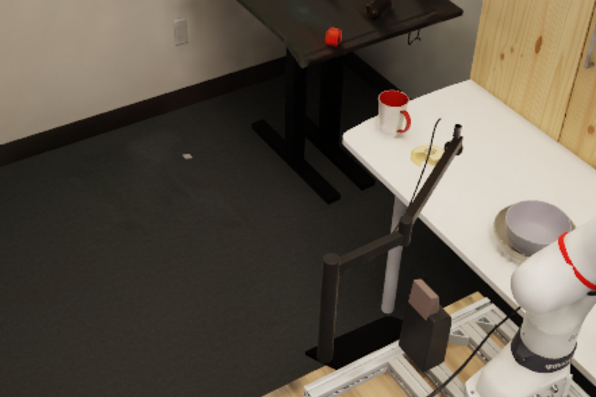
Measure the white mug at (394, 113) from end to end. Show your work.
True size ≈ 12.8 cm
Edge pixels: (394, 90), (394, 134)
Apparent size = 134 − 90 = 44 px
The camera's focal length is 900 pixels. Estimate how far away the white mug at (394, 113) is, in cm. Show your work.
Depth = focal length × true size ÷ apparent size = 900 × 12.8 ÷ 44 = 261.8 cm
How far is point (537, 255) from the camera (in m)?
1.612
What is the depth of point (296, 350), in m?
2.966
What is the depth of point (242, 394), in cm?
282.4
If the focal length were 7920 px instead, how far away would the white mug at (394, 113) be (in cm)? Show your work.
Depth = focal length × true size ÷ apparent size = 7920 × 12.8 ÷ 44 = 2304.0 cm
